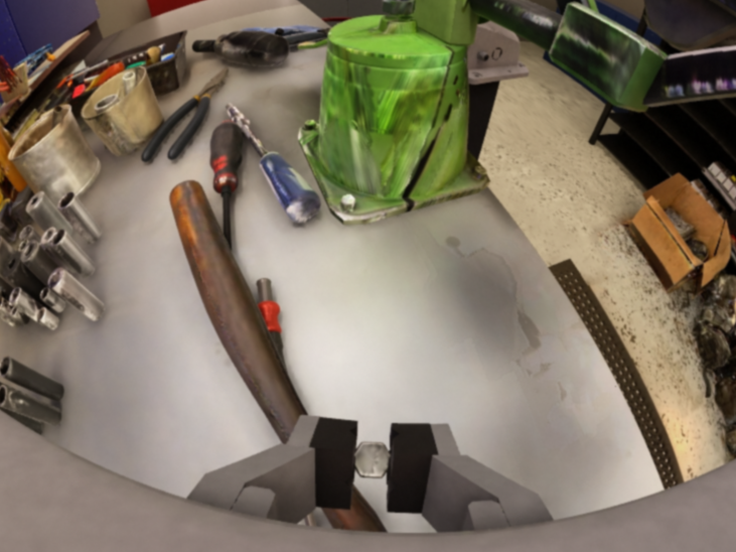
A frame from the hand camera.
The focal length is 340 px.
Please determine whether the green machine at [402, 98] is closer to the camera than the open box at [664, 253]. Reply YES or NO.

YES.

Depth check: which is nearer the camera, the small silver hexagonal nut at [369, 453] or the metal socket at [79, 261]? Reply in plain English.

Pretty sure it's the small silver hexagonal nut.

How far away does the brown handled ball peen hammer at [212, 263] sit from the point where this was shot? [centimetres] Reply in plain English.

Roughly 21.2 cm from the viewpoint.

